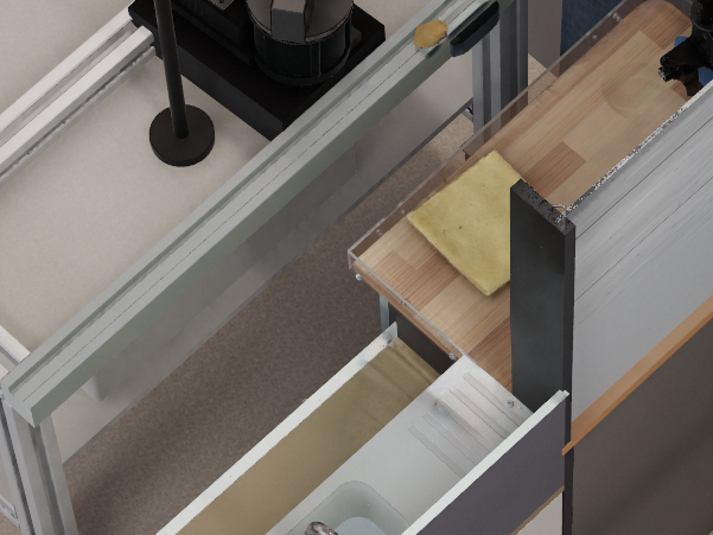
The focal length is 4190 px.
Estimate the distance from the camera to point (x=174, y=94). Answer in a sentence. From the viewpoint of this photo, point (x=174, y=94) is 3.74 metres away.
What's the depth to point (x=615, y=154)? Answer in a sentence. The camera sees point (x=615, y=154) at a depth of 3.74 metres.
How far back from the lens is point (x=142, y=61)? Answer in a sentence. As far as I can tell, point (x=142, y=61) is 3.86 metres from the camera.
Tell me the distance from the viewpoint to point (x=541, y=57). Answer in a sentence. In this image, the depth of point (x=541, y=57) is roughly 4.39 metres.
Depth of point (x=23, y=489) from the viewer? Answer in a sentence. The distance between the camera and point (x=23, y=489) comes out to 3.92 metres.
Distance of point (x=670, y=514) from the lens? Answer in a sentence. Relative to the camera, point (x=670, y=514) sits at a depth of 3.99 metres.
